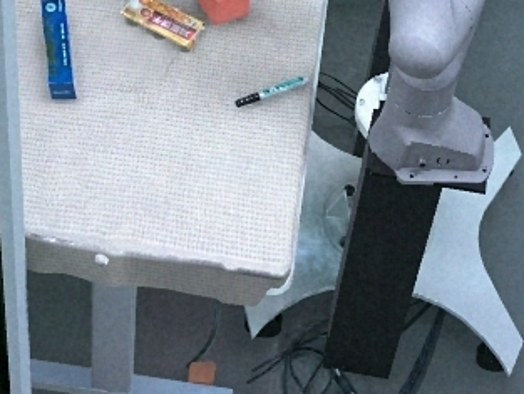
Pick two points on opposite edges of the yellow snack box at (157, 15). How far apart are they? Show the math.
True span ≈ 14.8 cm
Edge pixels: (130, 1), (197, 36)
Span in pixels = sqrt((197 - 130)^2 + (36 - 1)^2) = 76 px
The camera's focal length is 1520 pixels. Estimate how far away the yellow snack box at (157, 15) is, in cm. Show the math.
Distance = focal length * true span / span in pixels = 1520 * 14.8 / 76 = 296.0 cm
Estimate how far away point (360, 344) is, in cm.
310.7
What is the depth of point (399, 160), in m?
2.65
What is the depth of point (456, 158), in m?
2.65
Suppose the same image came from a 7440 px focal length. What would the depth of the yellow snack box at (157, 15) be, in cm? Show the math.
Distance = focal length * true span / span in pixels = 7440 * 14.8 / 76 = 1448.8 cm
